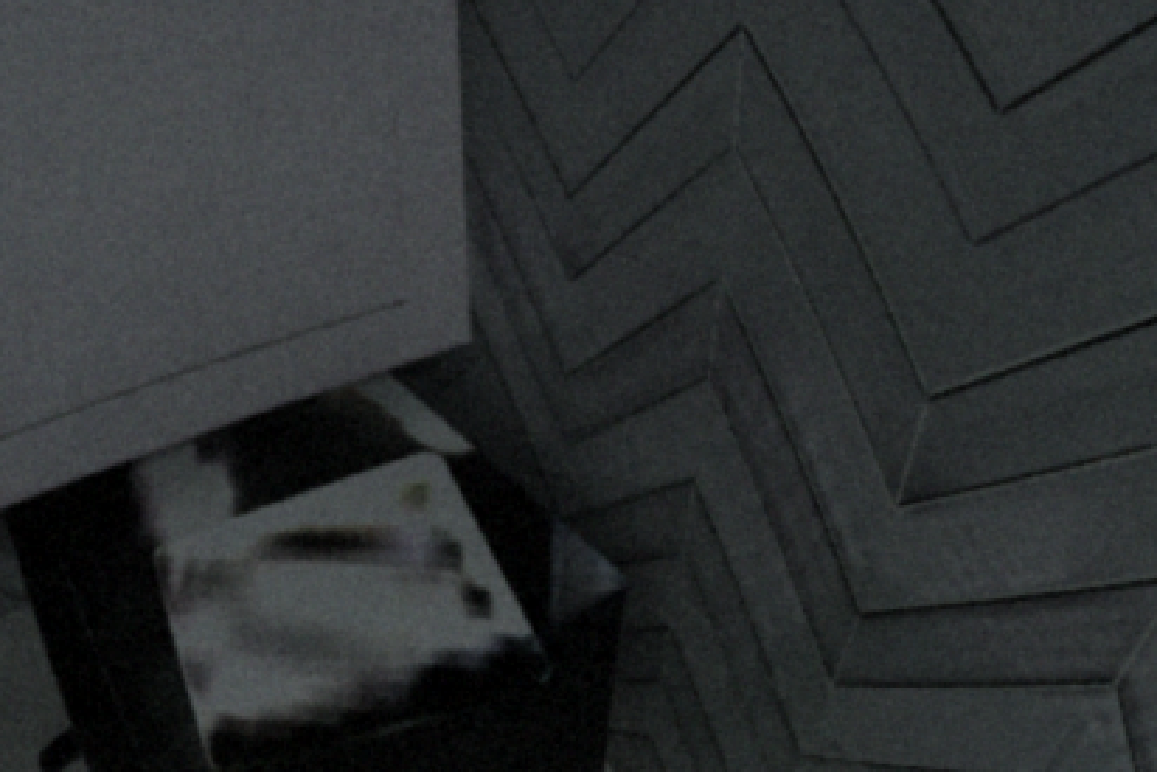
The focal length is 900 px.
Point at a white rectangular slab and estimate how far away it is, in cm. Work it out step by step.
Location: (318, 576)
Opposite edges: (183, 668), (496, 563)
Apparent span = sqrt((496 - 183)^2 + (668 - 563)^2) = 330 px
Physical span: about 21.4 cm
Distance from the camera = focal length * physical span / apparent span = 900 * 21.4 / 330 = 58.4 cm
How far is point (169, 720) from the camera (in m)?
0.528
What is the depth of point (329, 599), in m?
0.567
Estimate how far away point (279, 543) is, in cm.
61.0
